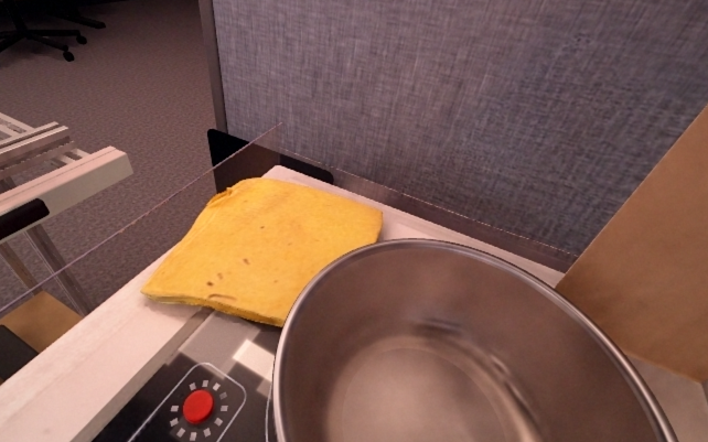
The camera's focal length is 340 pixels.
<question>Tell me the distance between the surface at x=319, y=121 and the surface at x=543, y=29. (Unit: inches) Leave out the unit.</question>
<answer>7.5</answer>
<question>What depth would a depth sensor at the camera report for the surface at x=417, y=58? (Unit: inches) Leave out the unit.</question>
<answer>10.3</answer>
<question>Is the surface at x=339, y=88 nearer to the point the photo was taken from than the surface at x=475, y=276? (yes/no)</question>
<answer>no</answer>
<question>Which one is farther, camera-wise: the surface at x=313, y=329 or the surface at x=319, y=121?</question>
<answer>surface at x=319, y=121</answer>
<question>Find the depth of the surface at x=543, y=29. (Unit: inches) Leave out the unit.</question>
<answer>8.8</answer>
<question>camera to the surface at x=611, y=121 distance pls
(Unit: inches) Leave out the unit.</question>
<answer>9.4</answer>
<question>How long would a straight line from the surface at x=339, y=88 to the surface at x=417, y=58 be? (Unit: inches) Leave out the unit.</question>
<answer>2.9</answer>
